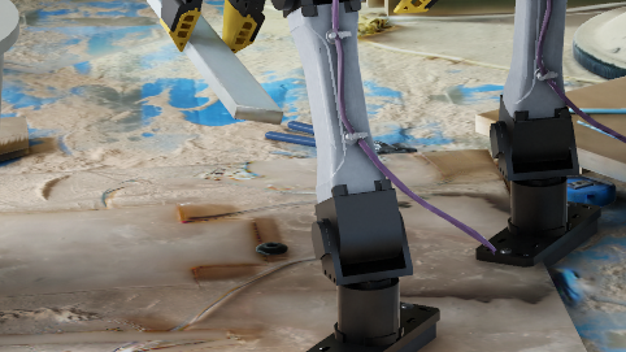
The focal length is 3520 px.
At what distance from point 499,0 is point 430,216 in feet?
3.097

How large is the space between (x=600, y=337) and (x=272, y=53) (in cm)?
115.7

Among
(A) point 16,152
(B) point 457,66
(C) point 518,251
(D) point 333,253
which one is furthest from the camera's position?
(B) point 457,66

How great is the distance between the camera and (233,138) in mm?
4340

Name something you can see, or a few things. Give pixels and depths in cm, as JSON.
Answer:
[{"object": "pale blue-grey plank", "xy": [242, 94], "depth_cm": 368.5}]

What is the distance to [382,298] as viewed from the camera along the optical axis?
11.490 ft

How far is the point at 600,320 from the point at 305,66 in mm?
434

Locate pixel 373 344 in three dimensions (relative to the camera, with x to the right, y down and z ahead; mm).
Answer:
(60, 168, 3511)

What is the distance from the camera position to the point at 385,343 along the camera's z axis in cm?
351.4

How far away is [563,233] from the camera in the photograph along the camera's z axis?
3879 millimetres

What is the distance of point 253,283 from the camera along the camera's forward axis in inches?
149.00

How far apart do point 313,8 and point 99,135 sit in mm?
894

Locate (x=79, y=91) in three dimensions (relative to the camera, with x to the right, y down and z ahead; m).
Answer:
(-0.301, -0.109, 4.550)

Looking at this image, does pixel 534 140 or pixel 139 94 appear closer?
pixel 534 140

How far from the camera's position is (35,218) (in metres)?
4.007

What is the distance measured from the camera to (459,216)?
398.6 centimetres

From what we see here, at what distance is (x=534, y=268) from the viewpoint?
3.811m

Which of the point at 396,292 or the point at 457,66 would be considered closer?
the point at 396,292
